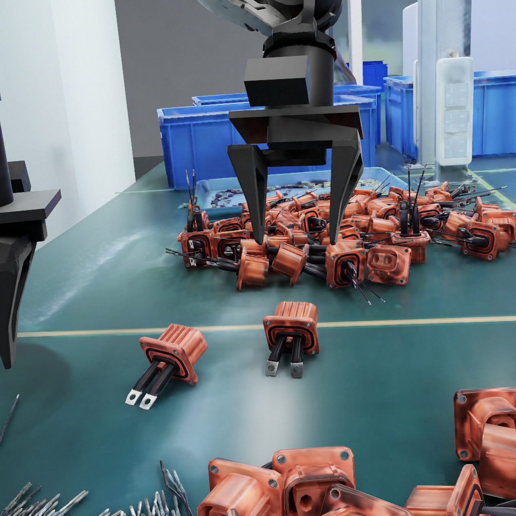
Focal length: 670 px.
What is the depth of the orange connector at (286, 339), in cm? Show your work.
True span ~ 4.0 cm
Endpoints: (267, 340), (318, 338)
Span in pixels = sqrt((318 - 267)**2 + (340 - 338)**2) = 51 px
Depth = focal length * true span / span in pixels = 670 * 4.0 / 51 = 52.5 cm
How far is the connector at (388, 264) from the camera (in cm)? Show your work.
True span ~ 4.4 cm
Endpoints: (365, 262), (409, 267)
Span in pixels = sqrt((409 - 365)**2 + (267 - 262)**2) = 44 px
Depth = focal length * true span / span in pixels = 670 * 4.4 / 44 = 67.0 cm
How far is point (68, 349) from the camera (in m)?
0.56
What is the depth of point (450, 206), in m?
0.84
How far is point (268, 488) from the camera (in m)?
0.31
